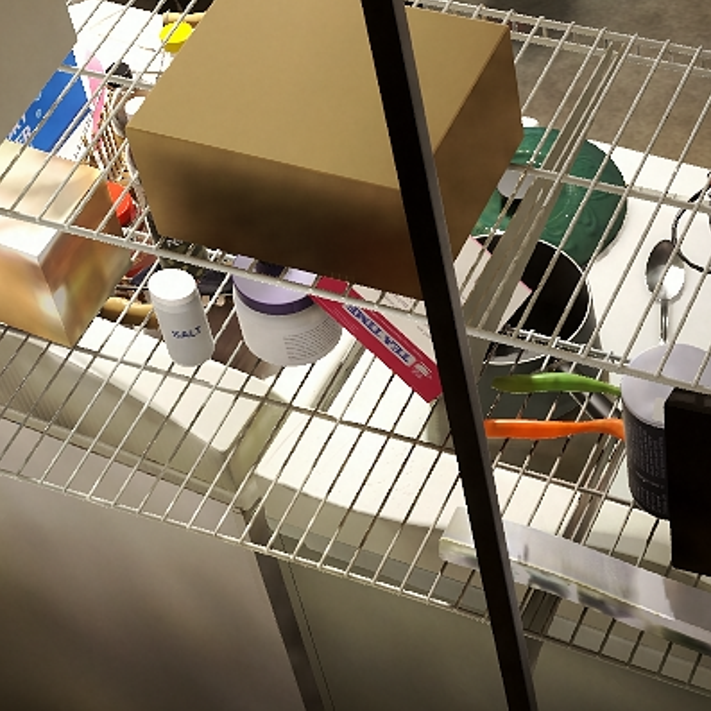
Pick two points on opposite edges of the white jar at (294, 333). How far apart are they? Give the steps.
Physical size ≈ 9.2 cm
Edge pixels: (240, 323), (338, 342)
Size in pixels = √((338 - 240)² + (342 - 323)²) = 100 px
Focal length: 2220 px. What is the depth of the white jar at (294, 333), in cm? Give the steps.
Depth = focal length · physical size / size in pixels = 2220 · 9.2 / 100 = 204.2 cm
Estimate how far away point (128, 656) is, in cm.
278.9
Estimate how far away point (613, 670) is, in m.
2.191
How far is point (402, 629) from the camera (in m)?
2.348
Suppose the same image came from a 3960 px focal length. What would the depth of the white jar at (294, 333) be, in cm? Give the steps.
Depth = focal length · physical size / size in pixels = 3960 · 9.2 / 100 = 364.3 cm
